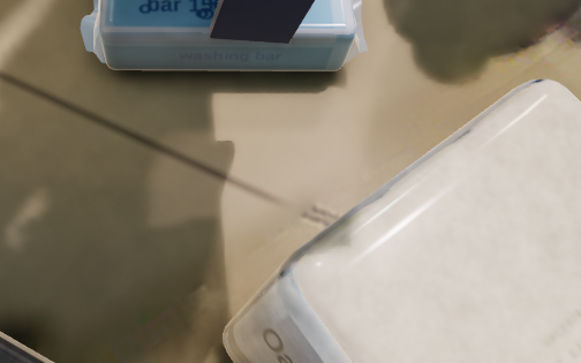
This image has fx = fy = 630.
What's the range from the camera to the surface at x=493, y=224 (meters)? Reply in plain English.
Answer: The camera is 0.137 m from the surface at x=493, y=224.
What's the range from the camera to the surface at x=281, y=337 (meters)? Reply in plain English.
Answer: The camera is 0.146 m from the surface at x=281, y=337.
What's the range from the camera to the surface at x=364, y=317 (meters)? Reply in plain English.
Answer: The camera is 0.125 m from the surface at x=364, y=317.
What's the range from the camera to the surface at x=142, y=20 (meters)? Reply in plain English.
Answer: The camera is 0.224 m from the surface at x=142, y=20.
